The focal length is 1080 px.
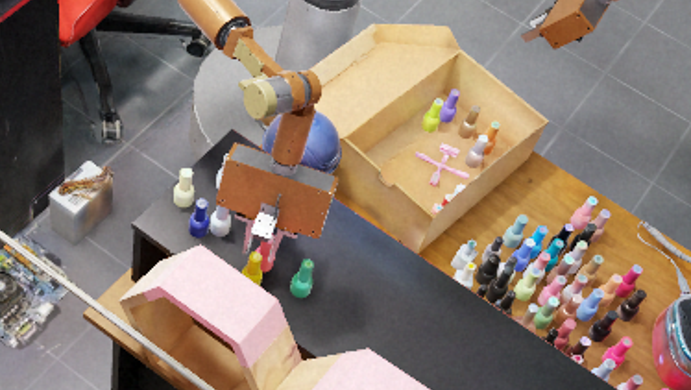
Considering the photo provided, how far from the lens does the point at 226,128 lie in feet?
8.792

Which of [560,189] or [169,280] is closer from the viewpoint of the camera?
[169,280]

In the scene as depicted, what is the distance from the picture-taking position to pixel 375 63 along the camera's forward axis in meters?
2.164

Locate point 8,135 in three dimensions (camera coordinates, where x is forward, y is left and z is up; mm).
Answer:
(2453, 776, 136)

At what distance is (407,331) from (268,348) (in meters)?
0.229

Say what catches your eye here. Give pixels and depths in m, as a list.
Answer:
- pink hexagon shelf (148, 313): 1.682 m
- grey power supply (69, 219): 2.704 m

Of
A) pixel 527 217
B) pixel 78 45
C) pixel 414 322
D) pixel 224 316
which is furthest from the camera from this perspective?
pixel 78 45

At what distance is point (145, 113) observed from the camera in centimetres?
309.0

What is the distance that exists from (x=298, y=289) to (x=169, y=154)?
146.7 centimetres

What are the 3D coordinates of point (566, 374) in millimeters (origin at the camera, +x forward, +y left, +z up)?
(1676, -336, -274)

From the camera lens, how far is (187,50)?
3247mm

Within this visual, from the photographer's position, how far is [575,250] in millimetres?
1960

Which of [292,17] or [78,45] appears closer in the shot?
[292,17]

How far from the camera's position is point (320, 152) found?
1.811 meters

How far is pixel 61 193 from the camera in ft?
8.838

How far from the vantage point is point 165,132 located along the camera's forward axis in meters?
3.065

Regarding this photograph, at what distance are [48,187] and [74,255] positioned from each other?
192 millimetres

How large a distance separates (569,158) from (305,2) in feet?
4.020
